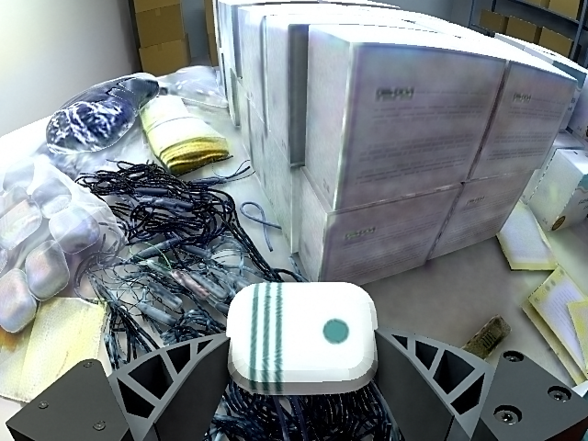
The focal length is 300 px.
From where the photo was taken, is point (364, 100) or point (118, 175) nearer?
point (364, 100)

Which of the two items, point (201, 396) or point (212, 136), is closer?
point (201, 396)

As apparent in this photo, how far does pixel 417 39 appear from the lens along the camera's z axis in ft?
0.39

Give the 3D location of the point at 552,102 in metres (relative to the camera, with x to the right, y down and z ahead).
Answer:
(0.188, -0.086, 0.149)

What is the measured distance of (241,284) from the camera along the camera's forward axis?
8.58 inches

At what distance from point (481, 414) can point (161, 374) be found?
87 mm

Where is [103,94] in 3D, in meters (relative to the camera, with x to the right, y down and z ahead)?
(-0.285, -0.189, 0.359)

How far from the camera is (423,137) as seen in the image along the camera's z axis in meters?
0.14

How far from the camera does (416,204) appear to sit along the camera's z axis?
178 mm

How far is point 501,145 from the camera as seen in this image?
0.17m

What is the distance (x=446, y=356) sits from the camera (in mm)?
79

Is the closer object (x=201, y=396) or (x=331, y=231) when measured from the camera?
(x=201, y=396)

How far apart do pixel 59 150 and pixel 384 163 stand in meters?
0.46

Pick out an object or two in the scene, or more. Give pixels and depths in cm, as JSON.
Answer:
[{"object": "white earphone case", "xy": [340, 343], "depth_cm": 10.2}, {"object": "stacked box", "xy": [372, 141], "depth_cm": 13.5}, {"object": "yellow-bordered sheet", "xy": [526, 242], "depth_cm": 25.2}]

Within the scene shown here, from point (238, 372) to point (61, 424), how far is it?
0.07m

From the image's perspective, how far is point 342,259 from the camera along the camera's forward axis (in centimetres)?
19.5

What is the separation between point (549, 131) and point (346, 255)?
194 millimetres

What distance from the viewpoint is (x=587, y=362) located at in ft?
0.48
